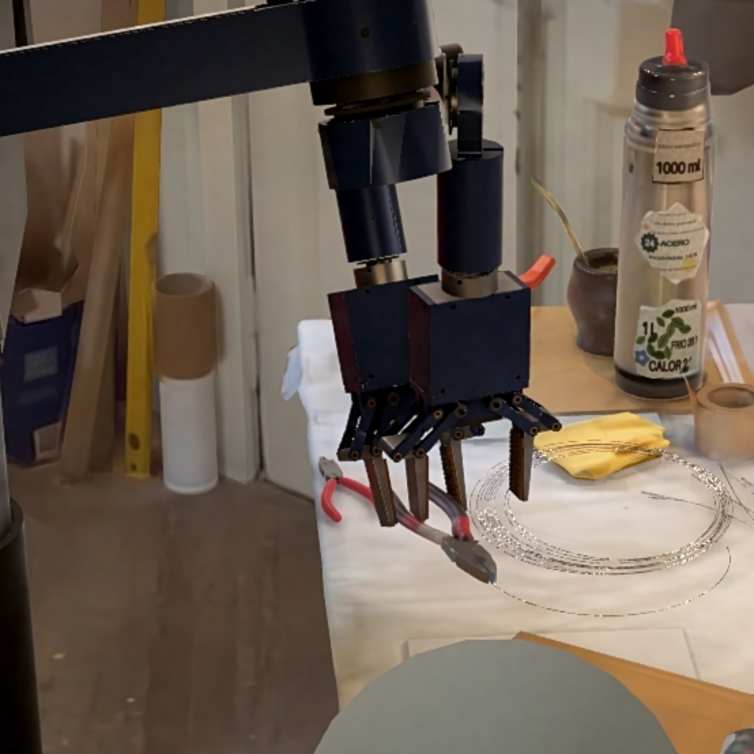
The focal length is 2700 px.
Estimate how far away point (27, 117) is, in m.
1.55
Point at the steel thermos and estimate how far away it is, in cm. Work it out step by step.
Position in the image: (656, 188)
Opposite edges: (658, 398), (672, 92)
Size in the image = √((672 - 658)² + (398 - 92)²) = 306 px
Physical size ≈ 28.9 cm
Depth = focal length × physical size / size in the image = 2700 × 28.9 / 306 = 255.0 cm
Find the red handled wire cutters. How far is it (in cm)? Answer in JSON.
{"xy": [327, 470], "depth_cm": 236.4}
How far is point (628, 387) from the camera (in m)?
2.48
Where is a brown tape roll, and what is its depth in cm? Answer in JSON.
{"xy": [713, 428], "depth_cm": 236.8}
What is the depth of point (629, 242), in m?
2.42
